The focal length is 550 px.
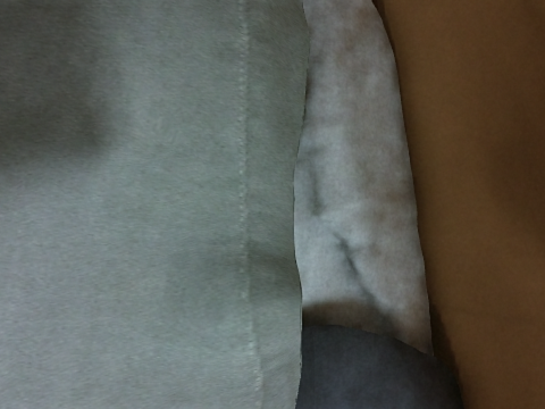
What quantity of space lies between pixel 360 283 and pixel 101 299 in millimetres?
119

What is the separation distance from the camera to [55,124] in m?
0.154

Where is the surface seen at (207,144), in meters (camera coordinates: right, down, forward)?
(-0.020, -0.018, 0.169)

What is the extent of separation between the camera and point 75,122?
156mm

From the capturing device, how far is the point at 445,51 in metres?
0.229

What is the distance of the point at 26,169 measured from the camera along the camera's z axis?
0.150 m

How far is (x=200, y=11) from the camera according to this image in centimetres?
17.6

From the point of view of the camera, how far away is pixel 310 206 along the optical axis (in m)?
0.230

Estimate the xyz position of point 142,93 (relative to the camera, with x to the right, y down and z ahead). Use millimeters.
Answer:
(-38, -33, 163)

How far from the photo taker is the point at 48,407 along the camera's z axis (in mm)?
148

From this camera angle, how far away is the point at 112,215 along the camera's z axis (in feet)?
0.516

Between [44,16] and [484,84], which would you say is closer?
[44,16]

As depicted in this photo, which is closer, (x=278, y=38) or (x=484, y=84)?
(x=278, y=38)

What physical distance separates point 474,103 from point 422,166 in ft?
0.137

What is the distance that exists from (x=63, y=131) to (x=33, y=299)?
0.153 ft

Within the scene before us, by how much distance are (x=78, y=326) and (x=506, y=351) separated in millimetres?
157

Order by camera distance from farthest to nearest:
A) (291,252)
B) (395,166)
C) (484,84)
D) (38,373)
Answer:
1. (395,166)
2. (484,84)
3. (291,252)
4. (38,373)

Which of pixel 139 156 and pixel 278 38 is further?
pixel 278 38

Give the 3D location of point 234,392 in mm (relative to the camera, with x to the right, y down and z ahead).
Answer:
(-11, 56, 165)

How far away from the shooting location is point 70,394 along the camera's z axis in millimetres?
150

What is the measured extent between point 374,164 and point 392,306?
0.062 m

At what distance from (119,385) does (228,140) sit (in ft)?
0.256

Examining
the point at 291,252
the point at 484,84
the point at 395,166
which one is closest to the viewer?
the point at 291,252
